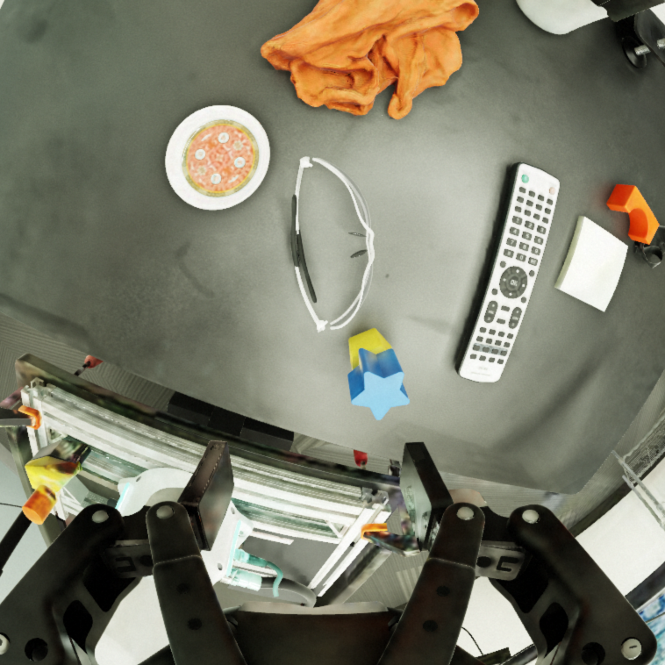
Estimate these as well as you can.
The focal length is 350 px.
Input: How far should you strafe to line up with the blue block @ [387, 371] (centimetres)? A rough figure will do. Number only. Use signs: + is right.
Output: 5
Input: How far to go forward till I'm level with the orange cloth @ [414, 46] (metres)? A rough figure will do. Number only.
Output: 0.14
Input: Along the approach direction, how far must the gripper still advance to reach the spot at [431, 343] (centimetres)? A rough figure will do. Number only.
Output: 19
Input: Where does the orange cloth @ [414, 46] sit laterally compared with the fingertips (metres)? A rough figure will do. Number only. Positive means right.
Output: 0.08
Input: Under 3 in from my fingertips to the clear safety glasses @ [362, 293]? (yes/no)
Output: No.
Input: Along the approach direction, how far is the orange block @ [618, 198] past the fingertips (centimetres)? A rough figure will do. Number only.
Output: 15
